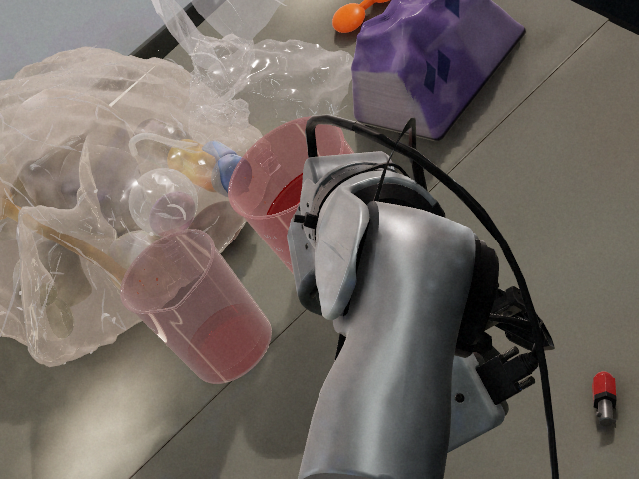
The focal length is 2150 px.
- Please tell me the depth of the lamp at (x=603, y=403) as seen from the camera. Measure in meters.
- approximately 1.36 m
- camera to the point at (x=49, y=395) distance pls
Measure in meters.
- approximately 1.68 m
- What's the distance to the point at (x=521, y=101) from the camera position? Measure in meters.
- approximately 1.62 m
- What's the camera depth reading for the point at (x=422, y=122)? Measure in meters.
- approximately 1.64 m
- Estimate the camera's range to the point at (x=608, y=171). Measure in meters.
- approximately 1.52 m
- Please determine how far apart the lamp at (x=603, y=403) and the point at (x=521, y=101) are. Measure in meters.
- approximately 0.33 m
